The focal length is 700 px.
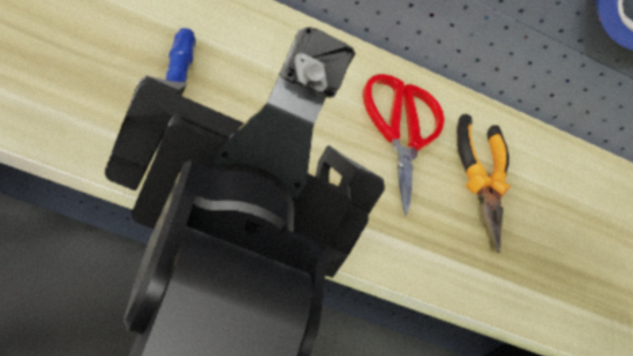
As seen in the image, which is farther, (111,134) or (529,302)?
(529,302)

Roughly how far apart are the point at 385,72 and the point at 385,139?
9.2cm

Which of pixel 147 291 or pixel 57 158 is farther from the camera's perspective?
pixel 57 158

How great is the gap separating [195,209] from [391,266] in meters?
0.304

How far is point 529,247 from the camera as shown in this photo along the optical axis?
26.26 inches

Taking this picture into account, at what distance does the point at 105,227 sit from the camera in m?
1.066

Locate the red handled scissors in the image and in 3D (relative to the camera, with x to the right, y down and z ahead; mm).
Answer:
(393, 128), at (73, -46, 660)

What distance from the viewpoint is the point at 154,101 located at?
0.350 m

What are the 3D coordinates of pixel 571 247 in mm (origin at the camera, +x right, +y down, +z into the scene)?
(252, 69, 694)

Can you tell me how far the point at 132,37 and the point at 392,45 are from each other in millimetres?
280

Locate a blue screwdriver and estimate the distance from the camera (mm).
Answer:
[179,66], 576 mm

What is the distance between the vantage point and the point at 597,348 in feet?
2.073

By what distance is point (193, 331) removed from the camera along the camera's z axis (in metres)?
0.262

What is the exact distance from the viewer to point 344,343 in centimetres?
128.2

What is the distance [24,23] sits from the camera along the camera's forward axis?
0.553m

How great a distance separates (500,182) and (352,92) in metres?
0.166

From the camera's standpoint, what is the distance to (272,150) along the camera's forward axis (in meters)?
0.343

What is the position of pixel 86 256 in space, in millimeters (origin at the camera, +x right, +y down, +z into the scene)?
(-385, 132, 1156)
